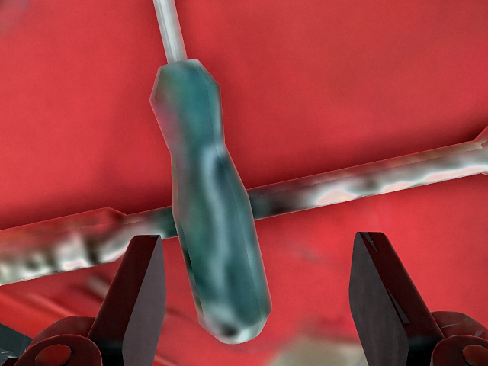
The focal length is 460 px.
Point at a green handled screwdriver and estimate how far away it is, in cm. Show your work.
Position in the image: (191, 126)
Edge pixels: (171, 177), (233, 163)
Size in pixels = √((233 - 171)² + (177 - 163)²) = 64 px
Real size ≈ 2.2 cm
Distance from the camera = focal length × real size / size in pixels = 460 × 2.2 / 64 = 15.8 cm
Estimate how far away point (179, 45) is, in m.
0.15
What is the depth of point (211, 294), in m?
0.16
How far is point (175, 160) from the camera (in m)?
0.15
